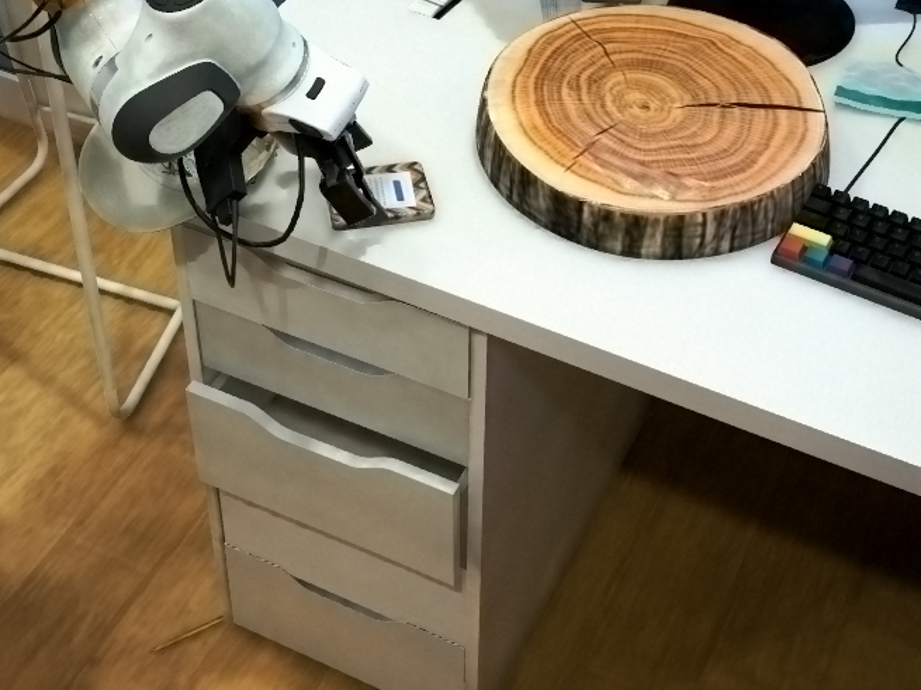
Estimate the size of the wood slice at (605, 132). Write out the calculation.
True span ~ 34.5 cm
Endpoints: (475, 132), (829, 132)
Apparent span = 829 - 475 = 354 px
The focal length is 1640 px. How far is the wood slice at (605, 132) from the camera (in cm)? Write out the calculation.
Distance = focal length * true span / apparent span = 1640 * 34.5 / 354 = 159.8 cm
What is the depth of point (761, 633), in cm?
210.6
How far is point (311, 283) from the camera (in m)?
1.635
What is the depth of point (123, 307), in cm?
259.0
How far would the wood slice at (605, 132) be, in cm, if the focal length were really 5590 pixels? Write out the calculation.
Distance = focal length * true span / apparent span = 5590 * 34.5 / 354 = 544.8 cm
